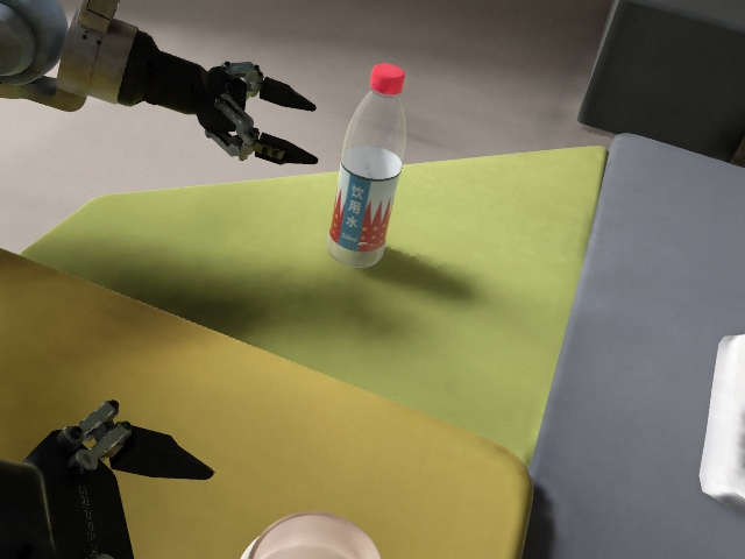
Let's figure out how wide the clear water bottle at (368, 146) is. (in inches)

2.4

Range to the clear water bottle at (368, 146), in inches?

29.5

